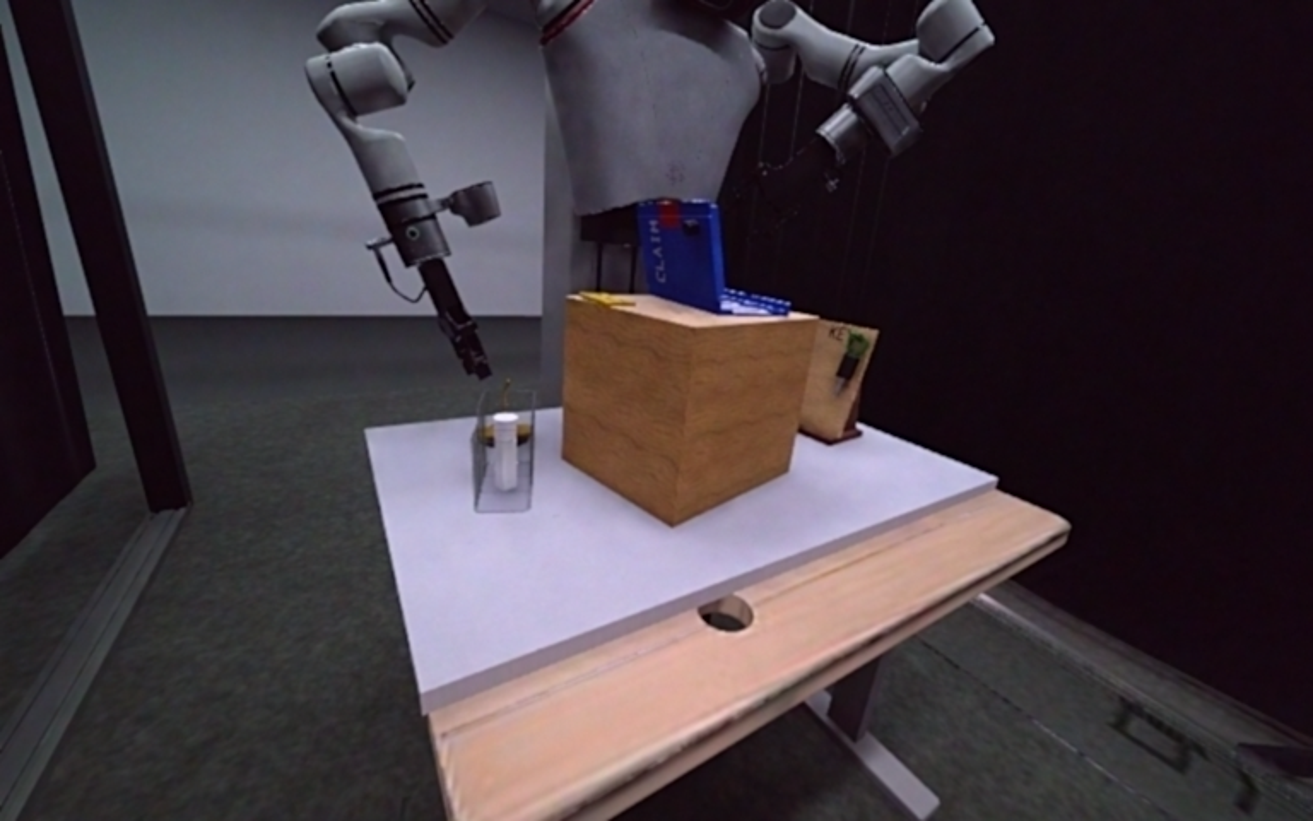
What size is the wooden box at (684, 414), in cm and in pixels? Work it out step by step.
Real span: about 31.3 cm
Endpoints: (562, 400), (798, 428)
Span in pixels = sqrt((798 - 562)^2 + (428 - 400)^2) = 238 px
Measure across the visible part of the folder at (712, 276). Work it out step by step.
Real span: about 11.3 cm
Endpoints: (712, 207), (712, 314)
Span in pixels = 314 - 207 = 107 px
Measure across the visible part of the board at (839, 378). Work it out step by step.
Real span: about 20.4 cm
Endpoints: (827, 446), (850, 325)
Span in pixels = sqrt((850 - 827)^2 + (446 - 325)^2) = 123 px
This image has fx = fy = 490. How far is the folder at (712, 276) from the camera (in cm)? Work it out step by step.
Depth = focal length * real span / span in pixels = 490 * 11.3 / 107 = 51.7 cm
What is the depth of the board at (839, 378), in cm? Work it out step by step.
Depth = focal length * real span / span in pixels = 490 * 20.4 / 123 = 81.3 cm
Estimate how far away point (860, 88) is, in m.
0.558
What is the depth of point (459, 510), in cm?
52.5
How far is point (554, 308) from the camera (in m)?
0.999
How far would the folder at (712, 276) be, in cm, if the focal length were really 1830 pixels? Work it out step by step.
Depth = focal length * real span / span in pixels = 1830 * 11.3 / 107 = 193.3 cm
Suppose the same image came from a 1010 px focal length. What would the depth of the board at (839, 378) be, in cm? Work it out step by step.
Depth = focal length * real span / span in pixels = 1010 * 20.4 / 123 = 167.5 cm
